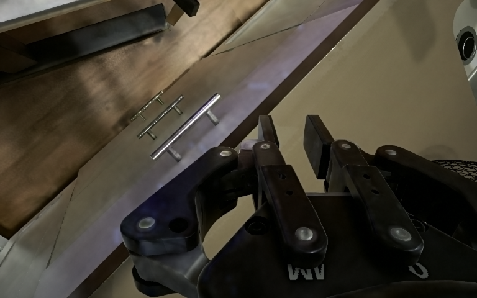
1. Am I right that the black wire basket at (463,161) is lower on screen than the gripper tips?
Yes.
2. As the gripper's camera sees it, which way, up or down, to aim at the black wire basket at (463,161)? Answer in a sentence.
Pointing the TCP at the black wire basket means moving it in the image down.
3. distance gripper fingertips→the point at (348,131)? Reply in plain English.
Straight-line range from the fingertips to the point at (348,131): 21.5 centimetres.
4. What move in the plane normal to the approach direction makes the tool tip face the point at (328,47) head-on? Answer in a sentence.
The planar move that aligns the end effector with the point at (328,47) is 8.0 centimetres right and 1.4 centimetres up.
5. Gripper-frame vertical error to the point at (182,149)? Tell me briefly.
Shift 13.7 centimetres down.
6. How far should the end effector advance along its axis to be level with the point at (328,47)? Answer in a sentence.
Only counting the approach direction, the point at (328,47) is forward of the fingertip plane by 19.4 centimetres.
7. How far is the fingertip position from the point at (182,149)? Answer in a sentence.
Measured from the fingertips, the point at (182,149) is 27.9 centimetres away.
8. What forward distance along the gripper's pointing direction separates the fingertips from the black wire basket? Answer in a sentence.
Projected onto the approach axis, the distance from the fingertips to the black wire basket comes to 16.5 centimetres.
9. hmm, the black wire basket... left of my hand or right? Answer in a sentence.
Relative to the end effector, the black wire basket falls on the right.
